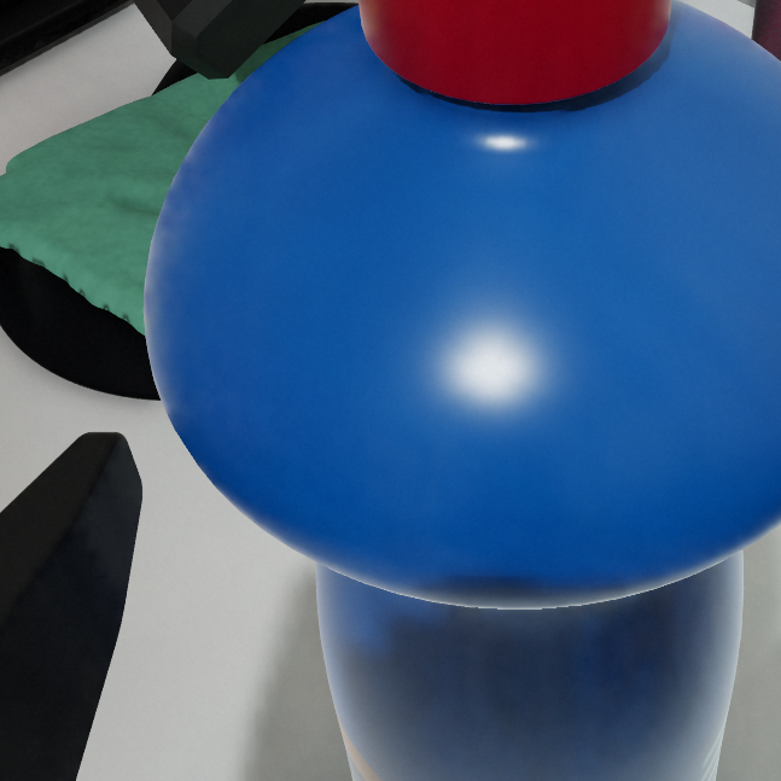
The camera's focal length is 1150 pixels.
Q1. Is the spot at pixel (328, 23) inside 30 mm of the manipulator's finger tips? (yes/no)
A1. No

